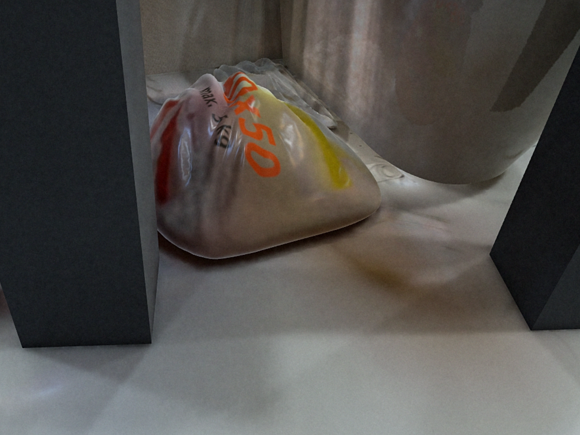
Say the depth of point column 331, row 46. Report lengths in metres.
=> 1.028 m
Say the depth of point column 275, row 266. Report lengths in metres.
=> 0.768 m
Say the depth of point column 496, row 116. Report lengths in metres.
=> 0.803 m
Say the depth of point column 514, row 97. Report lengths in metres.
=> 0.771 m
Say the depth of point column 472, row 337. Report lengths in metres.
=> 0.703 m
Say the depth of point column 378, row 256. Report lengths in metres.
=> 0.803 m
